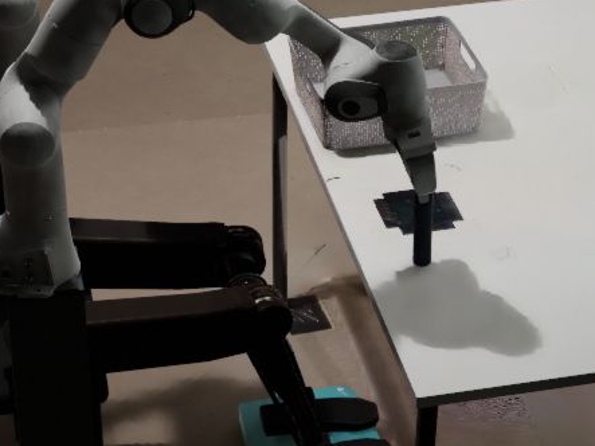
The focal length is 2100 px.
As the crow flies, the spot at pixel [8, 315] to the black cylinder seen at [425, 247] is 0.77 m.
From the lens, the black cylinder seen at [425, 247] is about 3.84 m away.
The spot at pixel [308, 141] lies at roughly 4.22 m from the camera.
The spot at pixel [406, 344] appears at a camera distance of 3.67 m.
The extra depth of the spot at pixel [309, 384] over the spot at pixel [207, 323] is 0.69 m.
